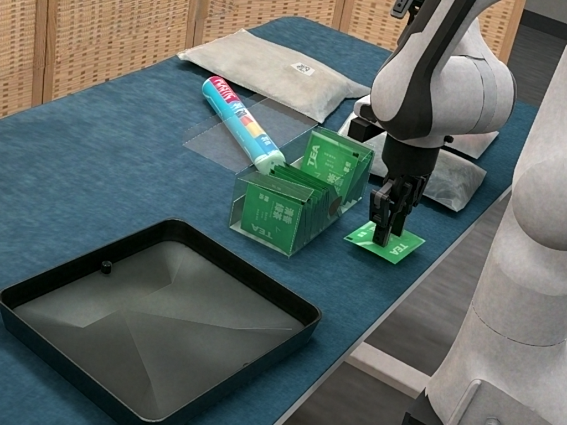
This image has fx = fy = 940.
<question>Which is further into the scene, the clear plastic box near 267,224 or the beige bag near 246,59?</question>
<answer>The beige bag.</answer>
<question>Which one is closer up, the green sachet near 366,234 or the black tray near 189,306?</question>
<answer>The black tray.</answer>
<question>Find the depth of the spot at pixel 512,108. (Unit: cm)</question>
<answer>113 cm.</answer>
